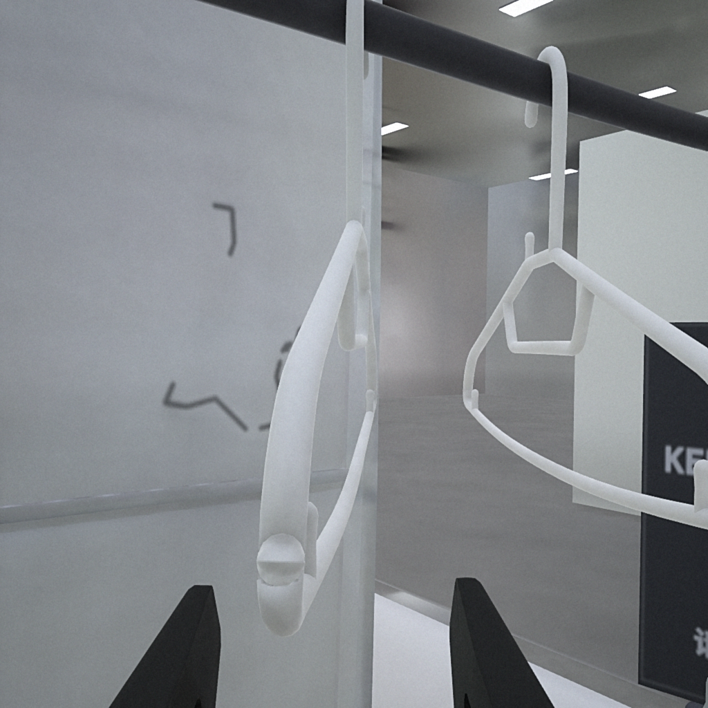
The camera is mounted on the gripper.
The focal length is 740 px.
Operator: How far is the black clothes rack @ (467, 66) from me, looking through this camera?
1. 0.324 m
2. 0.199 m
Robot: 1.
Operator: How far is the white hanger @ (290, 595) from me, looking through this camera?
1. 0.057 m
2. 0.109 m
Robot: 2.
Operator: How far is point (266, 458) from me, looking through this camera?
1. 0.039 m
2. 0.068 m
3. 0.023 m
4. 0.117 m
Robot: 4.
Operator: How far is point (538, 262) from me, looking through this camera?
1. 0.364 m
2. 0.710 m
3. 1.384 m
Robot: 1.
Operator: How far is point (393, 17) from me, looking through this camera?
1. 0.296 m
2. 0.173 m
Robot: 1.
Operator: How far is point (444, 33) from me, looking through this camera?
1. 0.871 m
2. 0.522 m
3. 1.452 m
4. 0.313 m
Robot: 4.
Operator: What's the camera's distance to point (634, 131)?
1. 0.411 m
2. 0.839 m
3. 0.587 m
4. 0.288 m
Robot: 1.
